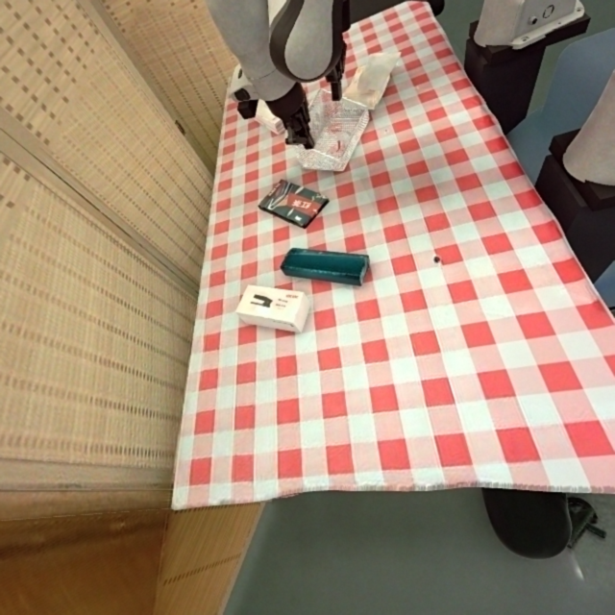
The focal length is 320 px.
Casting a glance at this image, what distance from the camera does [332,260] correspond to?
60.7 cm

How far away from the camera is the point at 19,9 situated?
57.5 centimetres

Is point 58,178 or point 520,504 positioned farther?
point 520,504

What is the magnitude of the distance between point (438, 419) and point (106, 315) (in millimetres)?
638

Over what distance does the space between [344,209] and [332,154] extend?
0.648 feet

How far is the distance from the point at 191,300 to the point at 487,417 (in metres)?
0.789

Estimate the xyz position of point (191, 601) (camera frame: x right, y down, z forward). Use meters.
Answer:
(-0.310, 0.786, 0.846)

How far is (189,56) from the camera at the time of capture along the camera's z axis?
1.192m

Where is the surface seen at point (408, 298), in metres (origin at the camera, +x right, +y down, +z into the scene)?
(0.180, -0.016, 0.561)

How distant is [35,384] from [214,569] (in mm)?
780

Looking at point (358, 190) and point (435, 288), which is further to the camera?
point (358, 190)

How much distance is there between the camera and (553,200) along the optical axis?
619 millimetres

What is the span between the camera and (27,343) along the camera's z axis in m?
0.490

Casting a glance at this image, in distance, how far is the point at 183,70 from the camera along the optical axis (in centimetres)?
122.8

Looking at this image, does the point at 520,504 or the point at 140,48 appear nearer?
the point at 520,504

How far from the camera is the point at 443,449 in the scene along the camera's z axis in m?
0.441

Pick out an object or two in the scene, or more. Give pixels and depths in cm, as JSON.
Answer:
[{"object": "small white box", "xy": [251, 307], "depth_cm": 60.1}, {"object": "dark teal case", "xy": [303, 265], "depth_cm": 62.4}, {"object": "tissue pack", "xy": [380, 63], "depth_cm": 82.4}, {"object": "white wire mesh basket", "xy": [315, 164], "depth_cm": 80.6}]

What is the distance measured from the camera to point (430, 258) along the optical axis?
0.585 meters
